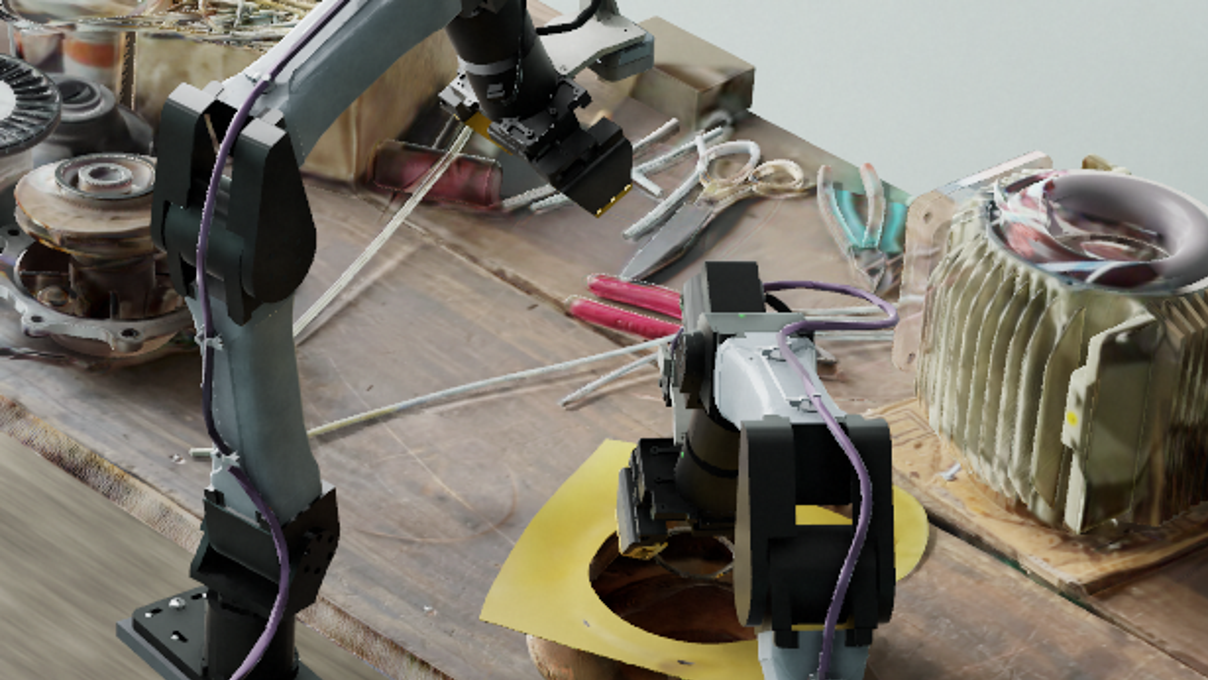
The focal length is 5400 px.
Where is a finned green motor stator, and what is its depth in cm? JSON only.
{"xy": [1055, 354], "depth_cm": 391.2}
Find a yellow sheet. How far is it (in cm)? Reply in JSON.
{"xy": [556, 606], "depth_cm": 369.2}
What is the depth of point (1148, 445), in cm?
395.6
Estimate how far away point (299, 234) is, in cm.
350.8
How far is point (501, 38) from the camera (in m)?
3.639
